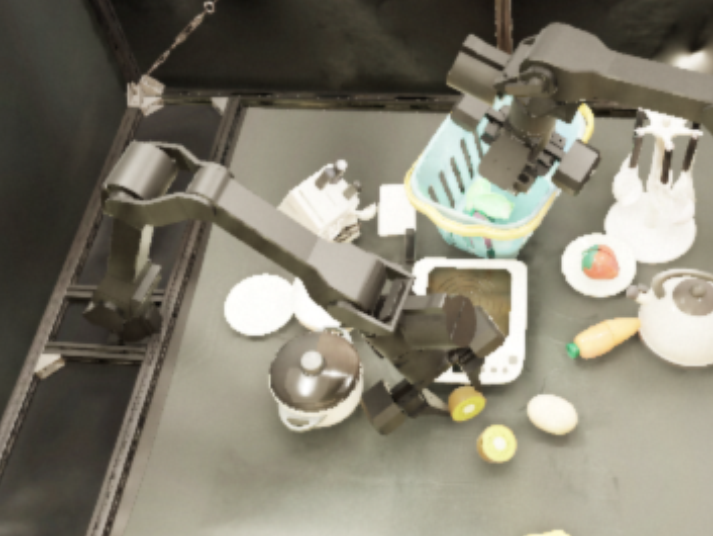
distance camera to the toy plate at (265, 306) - 4.5 feet.
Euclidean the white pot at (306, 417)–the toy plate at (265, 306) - 0.7 feet.
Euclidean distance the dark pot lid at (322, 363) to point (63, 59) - 1.9 feet.
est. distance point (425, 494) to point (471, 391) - 0.4 feet.
